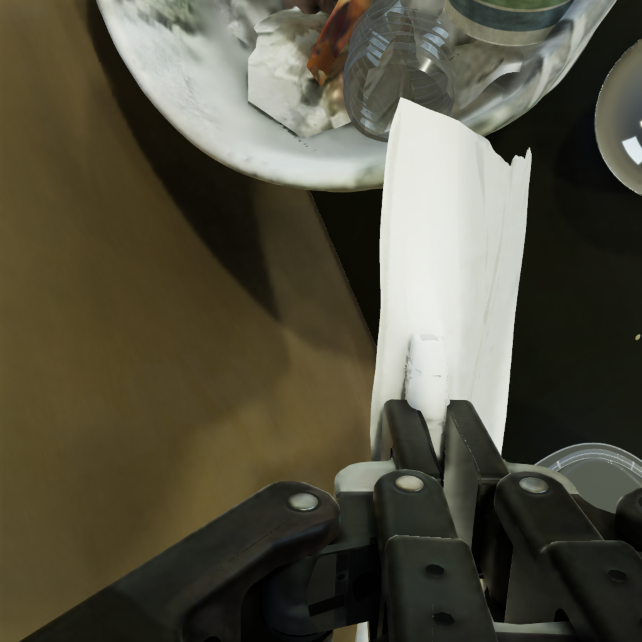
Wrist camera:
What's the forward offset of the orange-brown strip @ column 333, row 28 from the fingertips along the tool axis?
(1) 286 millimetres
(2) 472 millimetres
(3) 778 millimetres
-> 1
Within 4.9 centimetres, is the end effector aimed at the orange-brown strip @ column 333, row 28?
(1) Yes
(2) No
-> 2
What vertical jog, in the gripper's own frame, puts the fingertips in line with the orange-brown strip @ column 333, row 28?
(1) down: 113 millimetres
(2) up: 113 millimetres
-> 2
